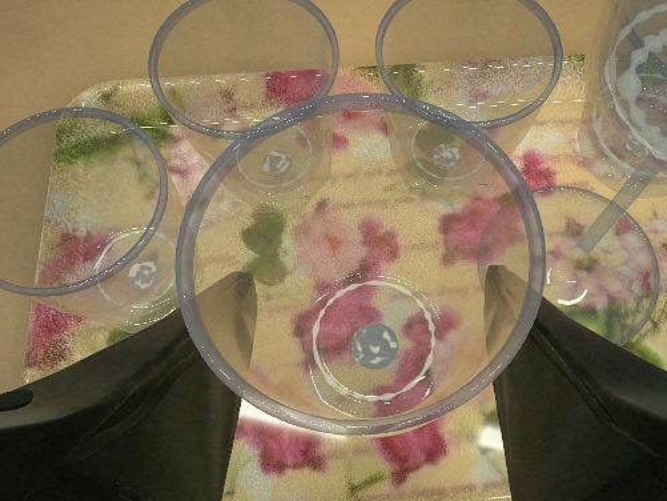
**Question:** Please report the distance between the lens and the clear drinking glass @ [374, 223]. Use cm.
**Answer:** 14.8 cm.

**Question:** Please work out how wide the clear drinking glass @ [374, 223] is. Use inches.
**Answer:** 2.5 in.

